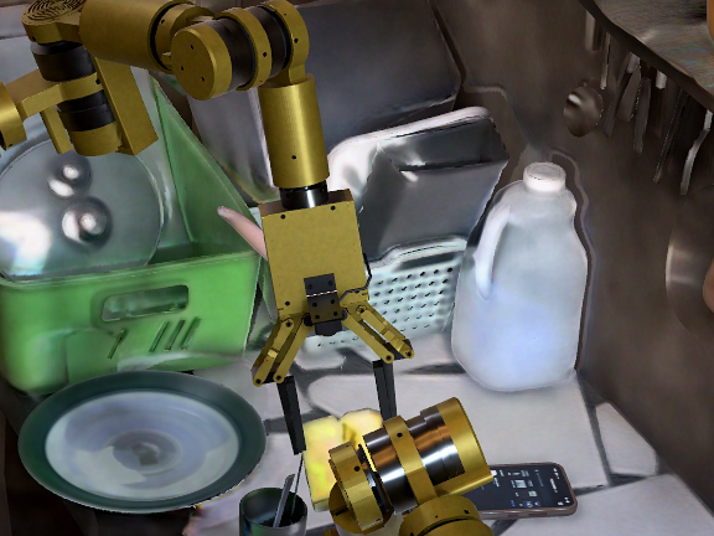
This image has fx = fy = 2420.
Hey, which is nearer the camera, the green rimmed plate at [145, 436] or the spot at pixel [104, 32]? the spot at pixel [104, 32]
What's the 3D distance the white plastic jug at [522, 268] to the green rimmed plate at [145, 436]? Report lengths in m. 0.44 meters
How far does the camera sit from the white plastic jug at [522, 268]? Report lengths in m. 2.57 meters
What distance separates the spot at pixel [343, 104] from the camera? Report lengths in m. 2.77 meters
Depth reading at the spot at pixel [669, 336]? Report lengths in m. 2.51 meters
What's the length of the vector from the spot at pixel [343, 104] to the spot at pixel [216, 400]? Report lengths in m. 0.40 meters
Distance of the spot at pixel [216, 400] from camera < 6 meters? yep
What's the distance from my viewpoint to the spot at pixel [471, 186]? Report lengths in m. 2.61 meters
